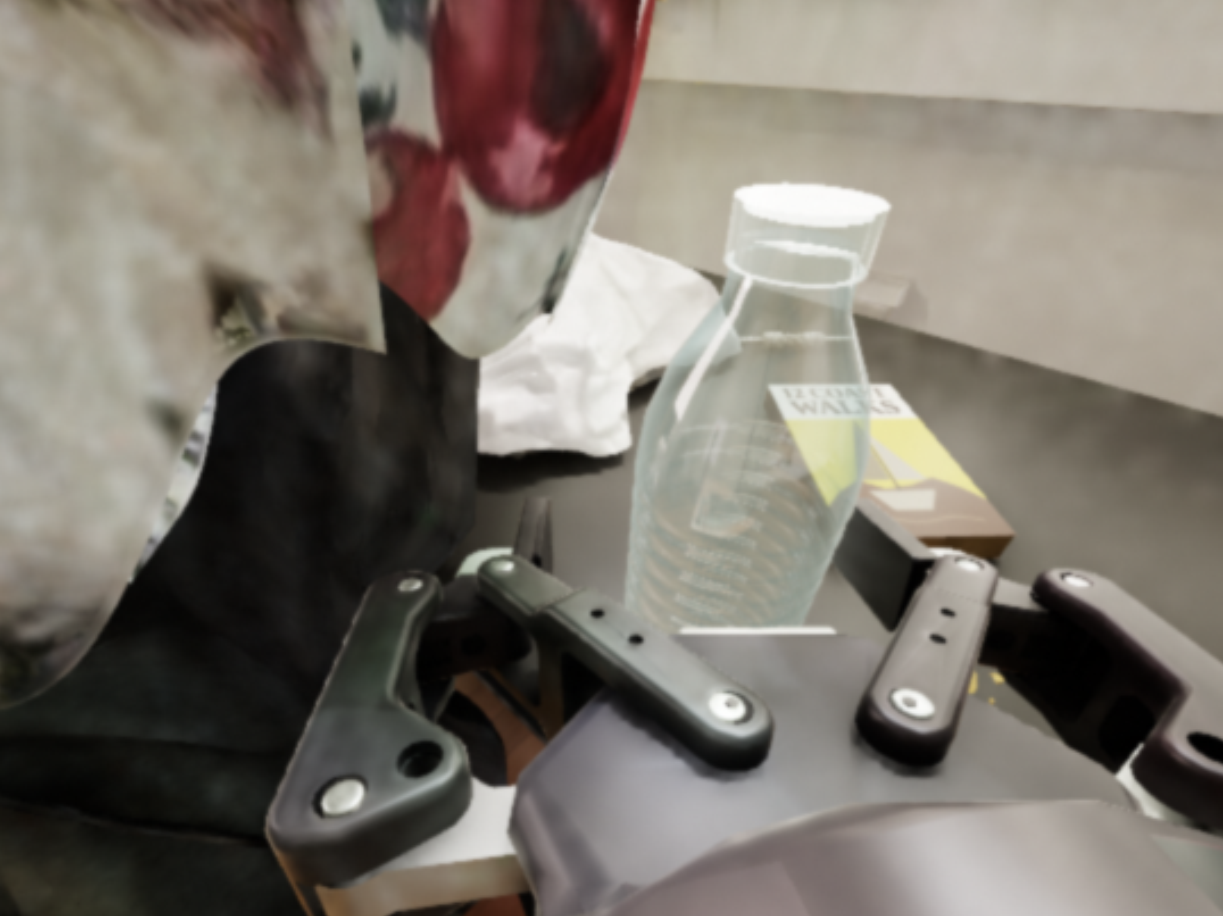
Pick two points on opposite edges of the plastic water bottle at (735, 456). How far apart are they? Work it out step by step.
Real size ≈ 5.4 cm
Endpoints: (639, 444), (863, 473)
Size in pixels = sqrt((863 - 639)^2 + (473 - 444)^2) = 226 px
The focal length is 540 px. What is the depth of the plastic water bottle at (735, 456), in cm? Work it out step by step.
Depth = focal length * real size / size in pixels = 540 * 5.4 / 226 = 12.9 cm
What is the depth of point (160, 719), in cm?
36.5
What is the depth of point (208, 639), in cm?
35.2
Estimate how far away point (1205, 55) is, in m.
0.546
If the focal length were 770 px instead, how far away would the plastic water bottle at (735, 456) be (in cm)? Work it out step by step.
Depth = focal length * real size / size in pixels = 770 * 5.4 / 226 = 18.4 cm
